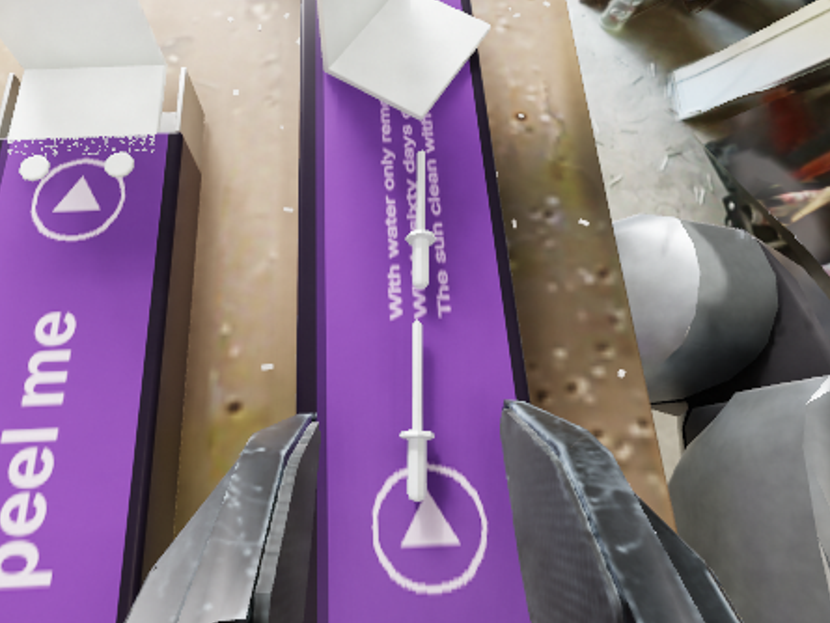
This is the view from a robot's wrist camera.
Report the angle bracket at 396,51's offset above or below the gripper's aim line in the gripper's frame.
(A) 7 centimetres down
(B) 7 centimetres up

B

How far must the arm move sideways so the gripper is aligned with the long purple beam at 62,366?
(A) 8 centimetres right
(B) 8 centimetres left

B

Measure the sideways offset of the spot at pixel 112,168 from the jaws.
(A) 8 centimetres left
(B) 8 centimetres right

A

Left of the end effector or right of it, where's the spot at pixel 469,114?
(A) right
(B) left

A

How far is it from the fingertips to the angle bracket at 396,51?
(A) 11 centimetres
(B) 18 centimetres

A

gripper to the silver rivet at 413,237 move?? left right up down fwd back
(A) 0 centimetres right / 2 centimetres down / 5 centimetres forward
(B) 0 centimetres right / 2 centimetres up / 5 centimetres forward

B

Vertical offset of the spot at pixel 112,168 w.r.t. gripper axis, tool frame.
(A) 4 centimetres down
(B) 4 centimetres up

B

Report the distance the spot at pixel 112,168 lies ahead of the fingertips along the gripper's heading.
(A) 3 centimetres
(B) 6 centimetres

B

